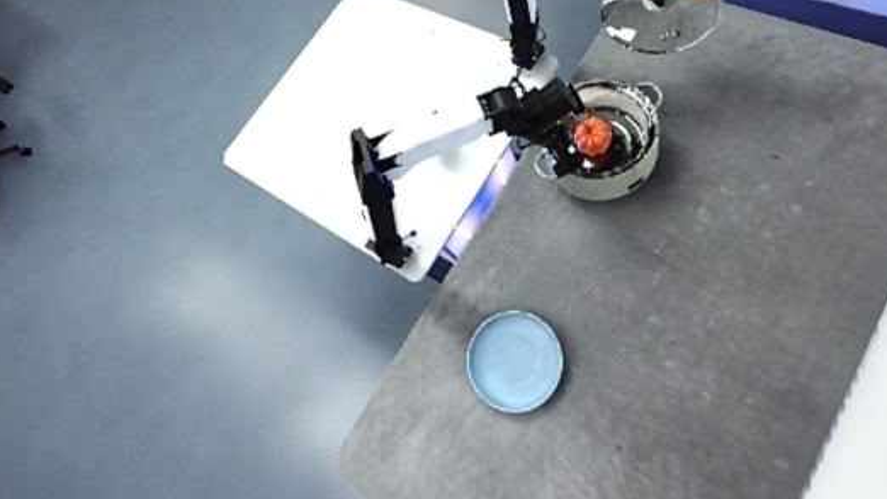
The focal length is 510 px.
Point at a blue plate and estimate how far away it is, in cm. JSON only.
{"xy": [520, 367], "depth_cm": 105.8}
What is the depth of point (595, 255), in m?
1.11
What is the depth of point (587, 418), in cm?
99.6
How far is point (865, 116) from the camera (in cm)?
107.0
